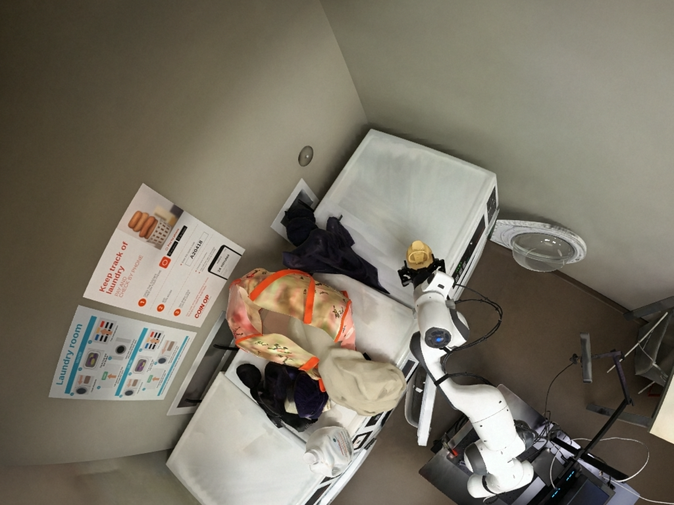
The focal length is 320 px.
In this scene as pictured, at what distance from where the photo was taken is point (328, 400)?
1.153 m

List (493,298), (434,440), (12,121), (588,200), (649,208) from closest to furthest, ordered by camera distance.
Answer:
(12,121), (649,208), (588,200), (434,440), (493,298)

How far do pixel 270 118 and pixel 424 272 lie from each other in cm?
81.7

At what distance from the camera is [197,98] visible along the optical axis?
86.6 centimetres

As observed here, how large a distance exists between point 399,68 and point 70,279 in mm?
1462

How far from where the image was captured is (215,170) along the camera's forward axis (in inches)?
42.00

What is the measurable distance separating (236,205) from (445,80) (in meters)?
0.991

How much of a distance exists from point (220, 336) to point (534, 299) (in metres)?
2.091

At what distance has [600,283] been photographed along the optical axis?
1682 millimetres

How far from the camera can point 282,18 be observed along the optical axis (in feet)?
3.131

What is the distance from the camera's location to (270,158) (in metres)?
1.278

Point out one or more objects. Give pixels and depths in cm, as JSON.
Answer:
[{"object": "white detergent jug", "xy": [335, 450], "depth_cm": 94.4}, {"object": "dark clothing", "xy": [336, 254], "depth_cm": 124.5}, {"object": "patterned bag", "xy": [259, 285], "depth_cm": 108.0}, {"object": "open washer door", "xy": [534, 239], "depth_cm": 149.7}, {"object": "dark cloth", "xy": [271, 390], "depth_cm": 114.6}]

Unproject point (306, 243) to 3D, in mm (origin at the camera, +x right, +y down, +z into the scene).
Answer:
(-119, -35, 1256)

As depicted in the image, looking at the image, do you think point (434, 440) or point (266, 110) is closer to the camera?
point (266, 110)

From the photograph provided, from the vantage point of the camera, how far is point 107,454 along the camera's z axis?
3.389ft

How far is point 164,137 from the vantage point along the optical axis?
0.836 m

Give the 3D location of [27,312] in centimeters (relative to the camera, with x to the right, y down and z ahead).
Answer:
(-89.6, 17.3, 62.0)

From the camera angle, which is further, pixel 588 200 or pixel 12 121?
pixel 588 200
